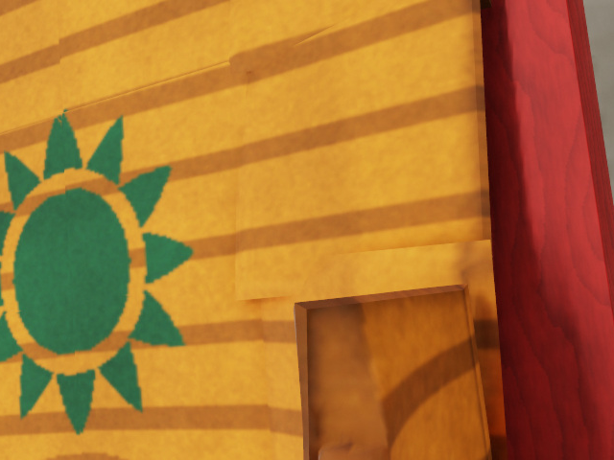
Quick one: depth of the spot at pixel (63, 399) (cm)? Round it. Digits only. 29
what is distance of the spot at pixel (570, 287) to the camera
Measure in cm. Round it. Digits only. 20
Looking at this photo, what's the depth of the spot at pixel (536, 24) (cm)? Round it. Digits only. 21
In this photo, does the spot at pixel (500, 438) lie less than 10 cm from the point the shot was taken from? nope
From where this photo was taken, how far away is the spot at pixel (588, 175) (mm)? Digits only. 203
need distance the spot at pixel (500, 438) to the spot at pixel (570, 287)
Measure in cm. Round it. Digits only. 5
